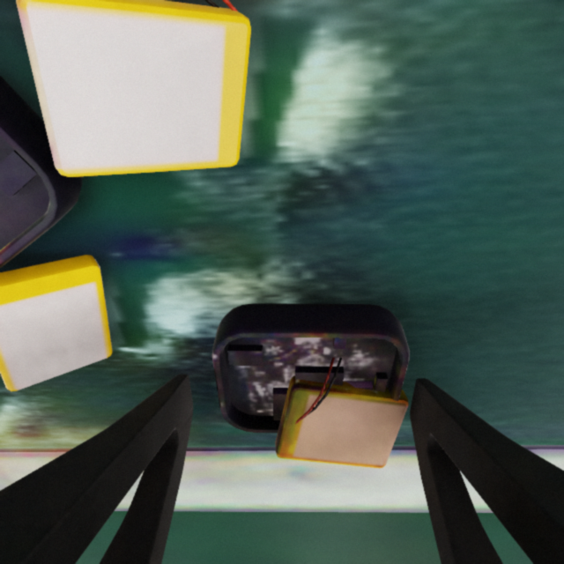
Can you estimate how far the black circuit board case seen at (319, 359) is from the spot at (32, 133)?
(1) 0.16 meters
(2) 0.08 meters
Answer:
(2) 0.08 meters
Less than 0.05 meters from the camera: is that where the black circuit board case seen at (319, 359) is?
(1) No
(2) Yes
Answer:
(1) No
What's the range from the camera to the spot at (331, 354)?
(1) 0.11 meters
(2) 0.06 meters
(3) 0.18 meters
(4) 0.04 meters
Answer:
(1) 0.11 meters
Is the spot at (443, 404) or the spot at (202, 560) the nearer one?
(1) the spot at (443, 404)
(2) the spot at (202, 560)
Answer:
(1) the spot at (443, 404)
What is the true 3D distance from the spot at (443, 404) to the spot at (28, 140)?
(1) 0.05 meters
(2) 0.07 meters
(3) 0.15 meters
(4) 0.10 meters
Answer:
(4) 0.10 meters
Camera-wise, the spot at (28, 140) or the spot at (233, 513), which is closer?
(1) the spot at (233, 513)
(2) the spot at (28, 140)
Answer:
(2) the spot at (28, 140)
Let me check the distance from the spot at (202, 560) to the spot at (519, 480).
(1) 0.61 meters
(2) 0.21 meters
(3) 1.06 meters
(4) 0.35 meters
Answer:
(2) 0.21 meters
